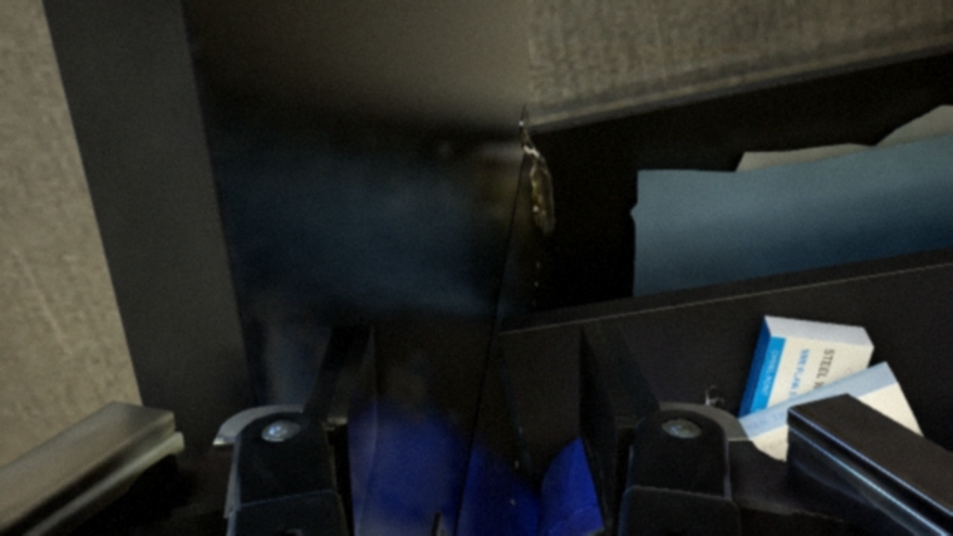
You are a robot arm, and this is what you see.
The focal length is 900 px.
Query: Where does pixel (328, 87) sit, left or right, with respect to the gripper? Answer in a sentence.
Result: Pixel (328, 87) is positioned to the gripper's left.
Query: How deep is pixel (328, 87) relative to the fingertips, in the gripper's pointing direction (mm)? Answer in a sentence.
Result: The forward offset of pixel (328, 87) from the gripper's fingertips along the gripper's axis is 34 millimetres.
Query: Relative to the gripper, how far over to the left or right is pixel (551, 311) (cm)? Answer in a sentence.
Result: To line the gripper up with pixel (551, 311), it needs to move 4.4 centimetres right.
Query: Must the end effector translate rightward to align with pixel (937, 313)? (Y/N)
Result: Y.
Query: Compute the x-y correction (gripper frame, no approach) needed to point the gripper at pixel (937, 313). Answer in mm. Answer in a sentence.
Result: Aligning the claw with pixel (937, 313) in the tool frame takes 250 millimetres right and 112 millimetres down.
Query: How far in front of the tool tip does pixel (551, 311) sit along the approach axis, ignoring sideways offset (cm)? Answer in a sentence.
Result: The remaining forward travel before the fingers are even with pixel (551, 311) is 34.9 centimetres.
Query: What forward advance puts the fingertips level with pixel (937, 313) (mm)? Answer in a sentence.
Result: The remaining forward travel before the fingers are even with pixel (937, 313) is 309 millimetres.
